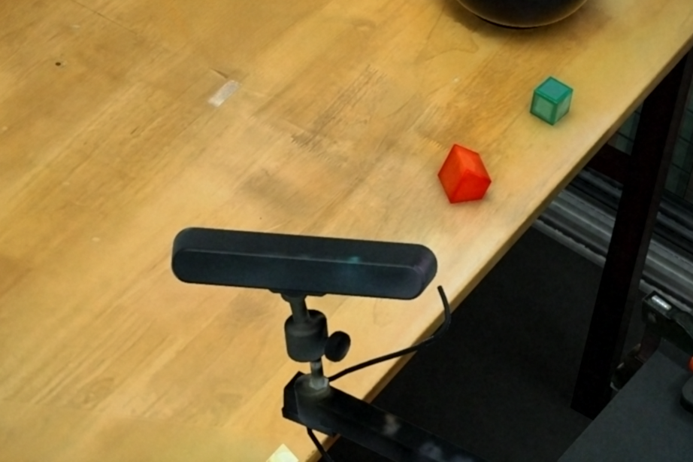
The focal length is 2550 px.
From this photo, how wide is the red block seen at (x=473, y=183)?
[A] 0.04 m [B] 0.11 m [C] 0.07 m
[A]
